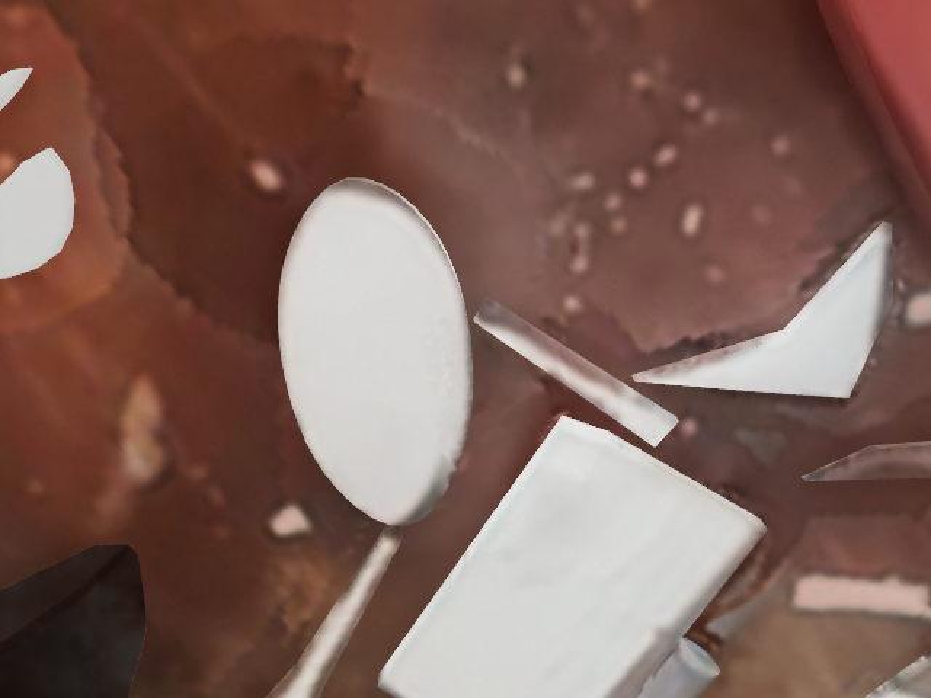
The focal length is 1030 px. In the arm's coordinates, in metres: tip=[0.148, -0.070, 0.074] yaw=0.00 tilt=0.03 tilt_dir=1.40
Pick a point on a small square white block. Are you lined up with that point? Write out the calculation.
Small square white block: at (598, 596)
Spot straight below the gripper: (524, 397)
Error right in the picture ≈ 0.011 m
Error up in the picture ≈ -0.032 m
Picture right, in the arm's axes = (cos(yaw), sin(yaw)) = (cos(0.00), sin(0.00)) = (1.000, 0.000)
Picture up, in the arm's axes = (-sin(yaw), cos(yaw)) = (0.000, 1.000)
Move = error right · picture right + error up · picture up = 0.011 · (1.000, 0.000) + (-0.032) · (0.000, 1.000) = (0.011, -0.032) m
Target = tip + move = (0.148, -0.070) + (0.011, -0.032) = (0.159, -0.102) m
Length of the move = √(0.011² + (-0.032)²) = 0.034 m
Lined up (within 0.02 m)? 0.034 ≥ 0.02, so no
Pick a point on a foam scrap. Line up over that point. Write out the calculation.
Foam scrap: at (828, 335)
Spot straight below the gripper: (524, 397)
Error right in the picture ≈ 0.046 m
Error up in the picture ≈ 0.011 m
Picture right, in the arm's axes = (cos(yaw), sin(yaw)) = (cos(0.00), sin(0.00)) = (1.000, 0.000)
Picture up, in the arm's axes = (-sin(yaw), cos(yaw)) = (0.000, 1.000)
Move = error right · picture right + error up · picture up = 0.046 · (1.000, 0.000) + 0.011 · (0.000, 1.000) = (0.046, 0.011) m
Target = tip + move = (0.148, -0.070) + (0.046, 0.011) = (0.194, -0.059) m
Length of the move = √(0.046² + 0.011²) = 0.047 m
Lined up before moving (within 0.02 m)? 0.047 ≥ 0.02, so no
